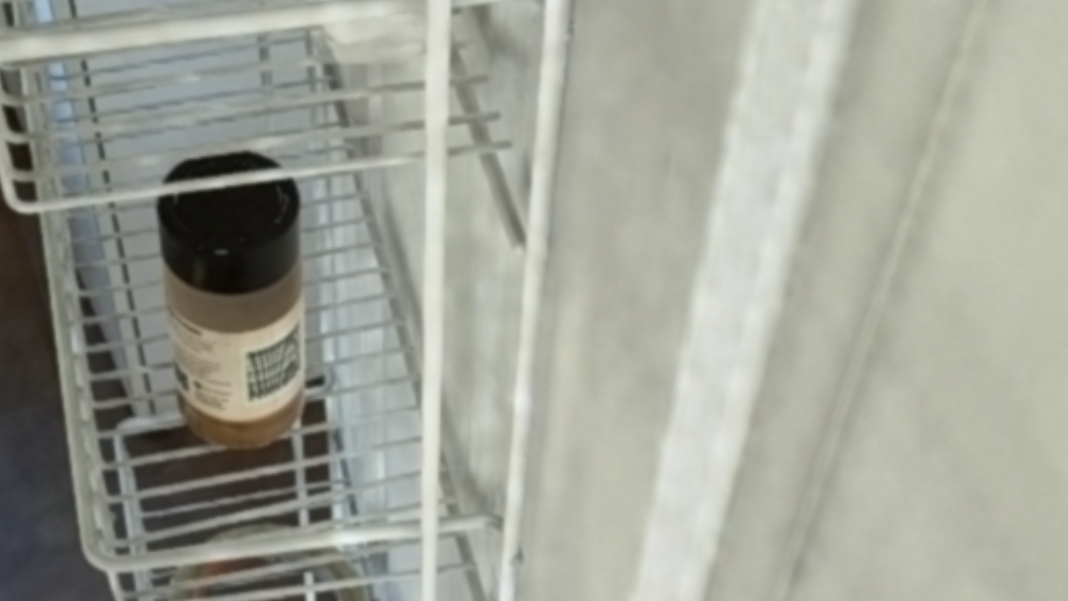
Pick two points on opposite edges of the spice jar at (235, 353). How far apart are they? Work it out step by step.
Actual span ~ 4.4 cm
Opposite edges: (170, 355), (304, 351)
Apparent span = sqrt((304 - 170)**2 + (355 - 351)**2) = 134 px
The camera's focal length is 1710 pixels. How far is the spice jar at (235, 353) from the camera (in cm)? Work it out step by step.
Distance from the camera = focal length * actual span / apparent span = 1710 * 4.4 / 134 = 56.1 cm
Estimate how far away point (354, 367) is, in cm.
83.7
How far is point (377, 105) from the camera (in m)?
0.67
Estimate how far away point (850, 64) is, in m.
0.23
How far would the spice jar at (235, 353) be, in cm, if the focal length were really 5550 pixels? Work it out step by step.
Distance from the camera = focal length * actual span / apparent span = 5550 * 4.4 / 134 = 182.2 cm
